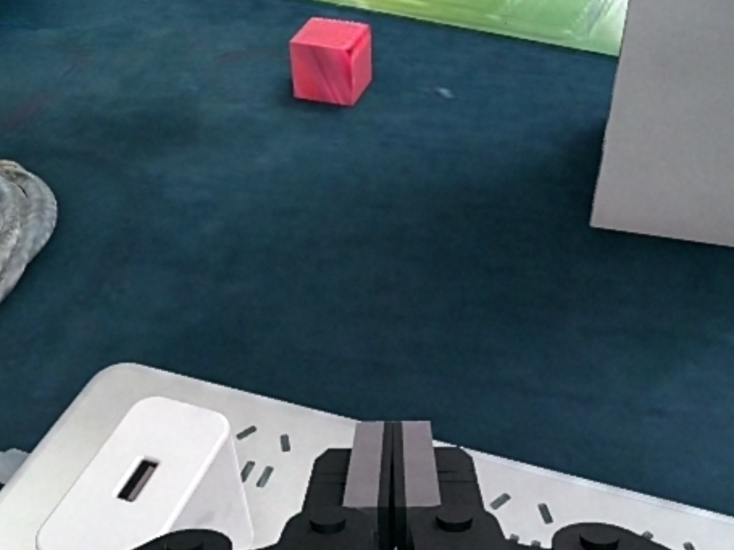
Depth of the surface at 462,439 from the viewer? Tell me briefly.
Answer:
31.0 centimetres.
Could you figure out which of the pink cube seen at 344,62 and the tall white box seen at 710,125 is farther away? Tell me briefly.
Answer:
The pink cube.
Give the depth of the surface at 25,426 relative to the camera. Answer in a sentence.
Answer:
It's 32.1 centimetres away.
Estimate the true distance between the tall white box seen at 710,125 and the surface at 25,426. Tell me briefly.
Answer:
roughly 30.1 centimetres
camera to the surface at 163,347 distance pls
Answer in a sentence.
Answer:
The camera is 35.2 centimetres from the surface at 163,347.
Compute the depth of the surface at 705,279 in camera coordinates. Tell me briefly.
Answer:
Approximately 37.5 centimetres.
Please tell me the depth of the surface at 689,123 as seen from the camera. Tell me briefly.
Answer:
Depth: 36.5 centimetres.
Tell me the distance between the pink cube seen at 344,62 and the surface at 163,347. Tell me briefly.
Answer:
21.2 centimetres
